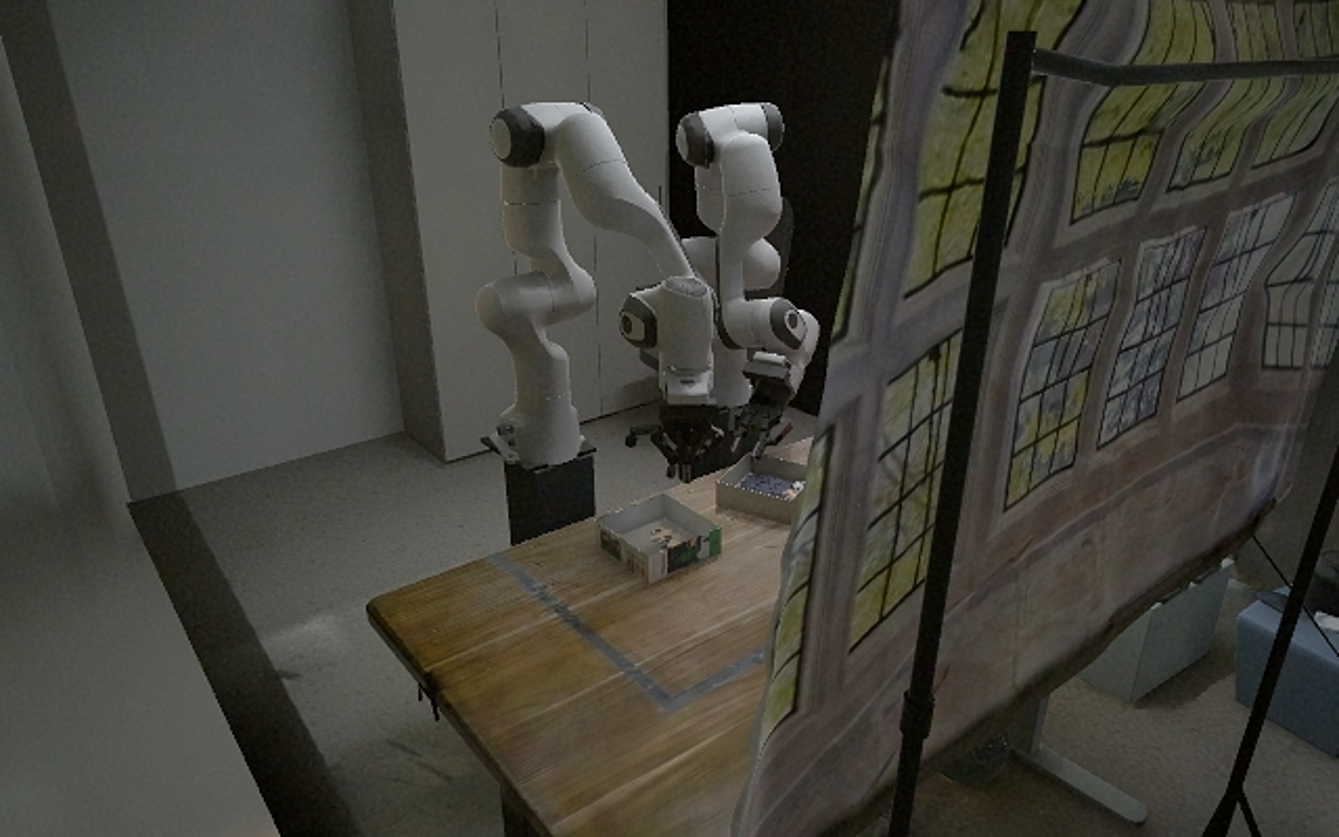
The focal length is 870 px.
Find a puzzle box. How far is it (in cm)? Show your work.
Pixel: (624, 528)
Edges: (608, 556), (708, 519)
Span in pixels = √((708 − 608)² + (556 − 519)²) = 107 px
Real span ≈ 18.2 cm
Depth = focal length × real span / span in pixels = 870 × 18.2 / 107 = 148.0 cm
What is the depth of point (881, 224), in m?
0.630
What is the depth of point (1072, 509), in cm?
115.5
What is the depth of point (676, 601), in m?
1.354
